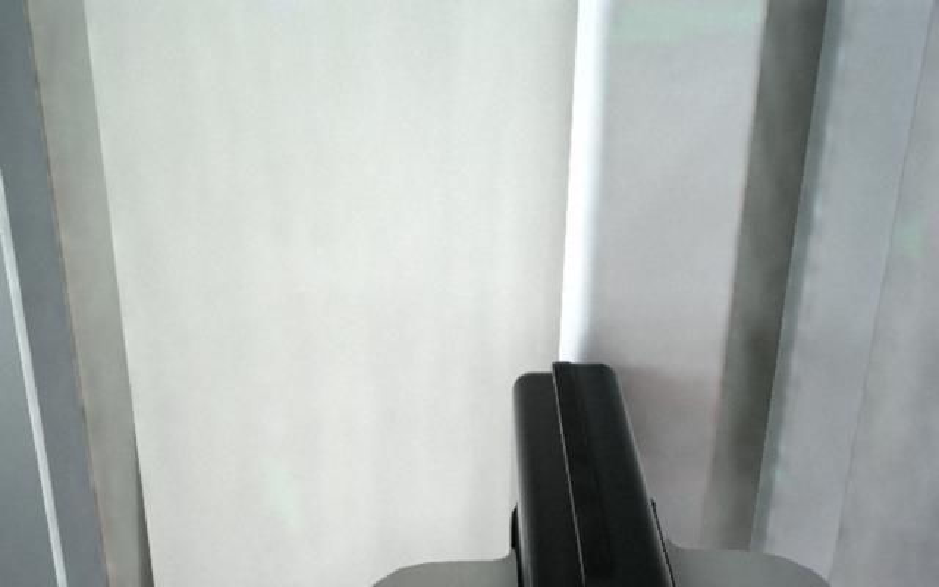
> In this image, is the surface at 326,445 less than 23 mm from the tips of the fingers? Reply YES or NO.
NO
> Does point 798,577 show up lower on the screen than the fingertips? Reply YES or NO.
YES
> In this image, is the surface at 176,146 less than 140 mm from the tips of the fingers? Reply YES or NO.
YES
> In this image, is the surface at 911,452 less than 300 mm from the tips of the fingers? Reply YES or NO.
YES
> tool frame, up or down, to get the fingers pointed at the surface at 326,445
down
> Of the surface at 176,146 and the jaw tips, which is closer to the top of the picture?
the surface at 176,146
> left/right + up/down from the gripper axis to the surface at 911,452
96 mm to the right, then 80 mm down
